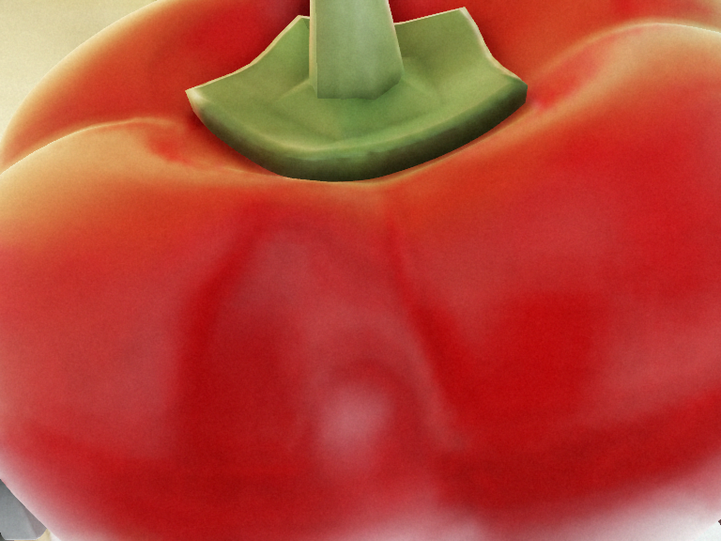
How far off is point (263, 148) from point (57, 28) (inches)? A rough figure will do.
6 inches
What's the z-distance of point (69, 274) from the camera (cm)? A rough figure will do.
2 centimetres
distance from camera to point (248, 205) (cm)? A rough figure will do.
2 centimetres
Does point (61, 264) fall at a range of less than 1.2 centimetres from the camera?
no
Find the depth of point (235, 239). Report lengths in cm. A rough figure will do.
2 centimetres
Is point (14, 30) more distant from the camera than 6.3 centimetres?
yes
